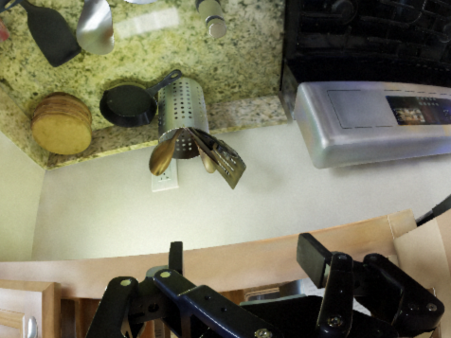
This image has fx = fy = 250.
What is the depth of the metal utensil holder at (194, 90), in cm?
59.0
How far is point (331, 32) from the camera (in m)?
0.469
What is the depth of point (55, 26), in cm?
39.0
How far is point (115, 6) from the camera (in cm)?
38.4
